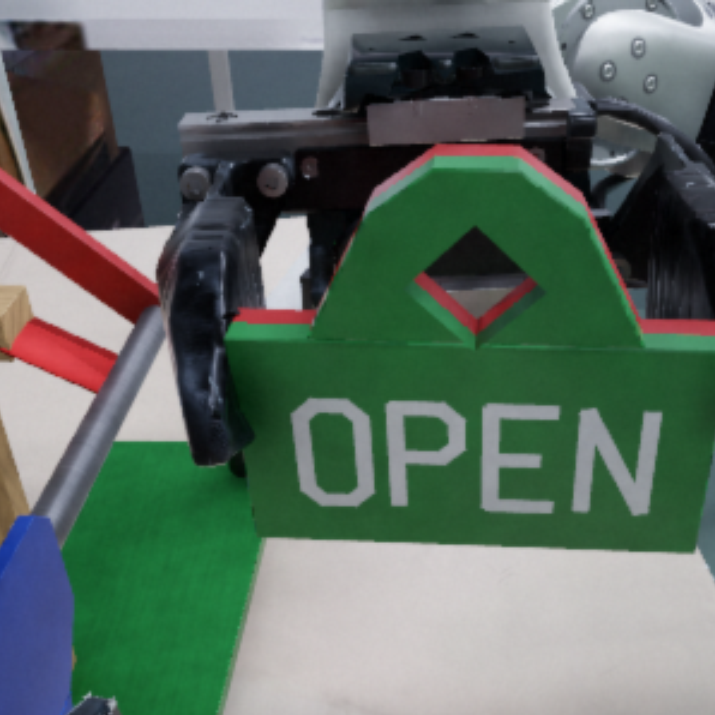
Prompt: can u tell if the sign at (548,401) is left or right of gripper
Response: right

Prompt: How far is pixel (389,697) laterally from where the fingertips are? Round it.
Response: left 1 in

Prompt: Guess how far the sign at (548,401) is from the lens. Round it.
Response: around 5 in

